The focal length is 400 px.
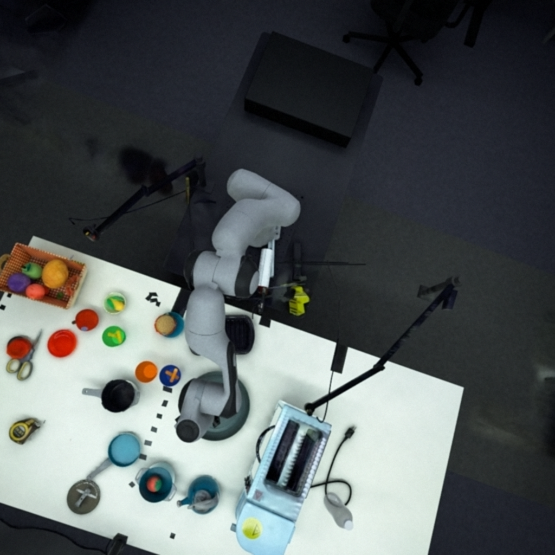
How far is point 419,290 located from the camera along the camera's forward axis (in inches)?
66.55

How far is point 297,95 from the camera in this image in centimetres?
171.5

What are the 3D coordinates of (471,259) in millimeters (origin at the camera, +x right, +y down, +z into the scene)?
(1270, -119, 2638)

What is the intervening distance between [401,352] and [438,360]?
9.21 inches

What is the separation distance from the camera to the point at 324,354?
63.93 inches

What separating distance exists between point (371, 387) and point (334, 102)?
3.937ft

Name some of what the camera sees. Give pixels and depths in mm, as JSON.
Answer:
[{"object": "toy hamburger", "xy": [165, 328], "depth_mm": 1508}, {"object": "black pot", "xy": [114, 401], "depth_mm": 1498}, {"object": "teal pot", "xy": [167, 482], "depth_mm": 1464}, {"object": "teal frying pan", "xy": [117, 452], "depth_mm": 1465}, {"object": "light blue toaster", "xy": [270, 491], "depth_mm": 1311}, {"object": "pot lid", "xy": [77, 503], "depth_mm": 1406}]

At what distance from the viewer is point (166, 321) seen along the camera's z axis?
151.3 cm

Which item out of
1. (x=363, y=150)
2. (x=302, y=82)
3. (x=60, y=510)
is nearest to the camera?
(x=60, y=510)

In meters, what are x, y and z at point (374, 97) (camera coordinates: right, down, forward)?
(0.445, -0.826, 1.854)

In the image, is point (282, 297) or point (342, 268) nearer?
point (282, 297)

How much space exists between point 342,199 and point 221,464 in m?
1.166

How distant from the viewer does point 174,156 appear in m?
2.554

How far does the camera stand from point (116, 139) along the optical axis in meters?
2.535

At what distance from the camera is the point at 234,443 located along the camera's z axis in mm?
1518

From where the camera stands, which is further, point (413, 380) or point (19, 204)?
point (19, 204)

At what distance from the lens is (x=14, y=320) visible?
1520mm

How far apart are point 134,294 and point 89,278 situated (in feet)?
0.603
